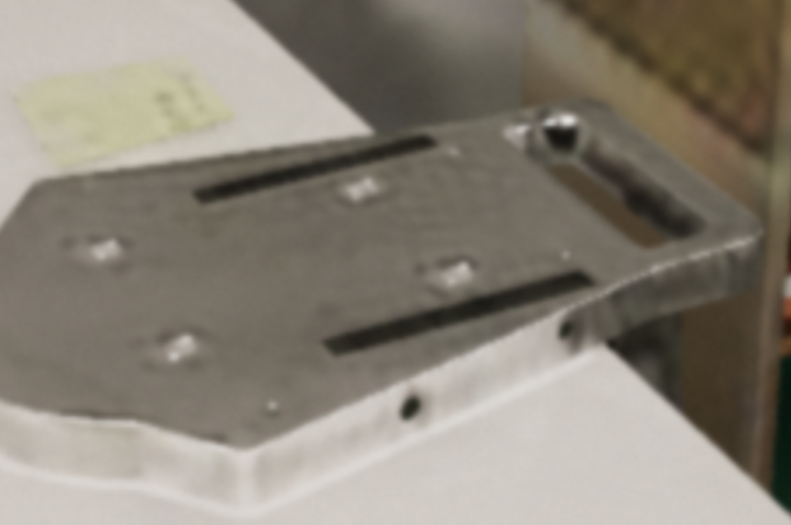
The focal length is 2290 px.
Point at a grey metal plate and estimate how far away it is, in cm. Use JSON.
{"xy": [152, 327], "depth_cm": 73.4}
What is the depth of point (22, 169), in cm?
87.9
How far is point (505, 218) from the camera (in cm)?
79.5
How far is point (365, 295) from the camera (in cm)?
75.0
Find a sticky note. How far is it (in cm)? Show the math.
Location: (166, 92)
Endpoints: (32, 126), (213, 90)
Apparent size = √((213 - 32)² + (126 - 90)²) = 185 px
Physical size ≈ 7.6 cm
Distance = focal length · physical size / apparent size = 2290 · 7.6 / 185 = 94.1 cm
